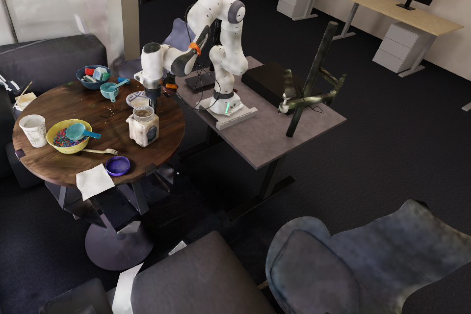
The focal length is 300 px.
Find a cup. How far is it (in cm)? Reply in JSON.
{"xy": [31, 129], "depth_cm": 118.4}
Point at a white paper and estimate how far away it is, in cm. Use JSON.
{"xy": [91, 177], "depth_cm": 116.7}
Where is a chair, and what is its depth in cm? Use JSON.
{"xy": [365, 289], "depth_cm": 159.0}
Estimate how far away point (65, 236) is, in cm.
210.1
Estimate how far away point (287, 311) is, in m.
1.521
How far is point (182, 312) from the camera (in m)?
1.495
